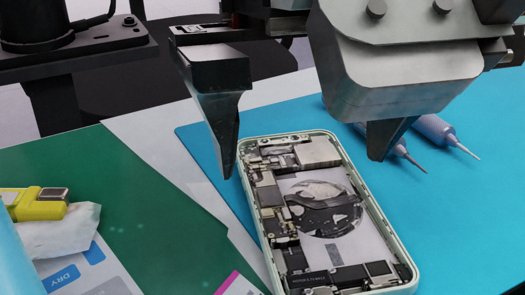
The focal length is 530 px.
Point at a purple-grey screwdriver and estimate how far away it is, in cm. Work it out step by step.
Position in the image: (441, 135)
Opposite edges: (443, 146), (455, 129)
Apparent span = √((455 - 443)² + (146 - 129)²) = 21 px
True span ≈ 1.4 cm
Distance = focal length × true span / apparent span = 530 × 1.4 / 21 = 35.3 cm
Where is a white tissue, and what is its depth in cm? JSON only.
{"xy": [71, 237], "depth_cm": 28.6}
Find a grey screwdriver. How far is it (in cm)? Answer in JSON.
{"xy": [399, 146], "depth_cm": 34.4}
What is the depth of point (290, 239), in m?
0.281
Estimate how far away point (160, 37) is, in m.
1.224
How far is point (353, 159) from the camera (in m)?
0.352
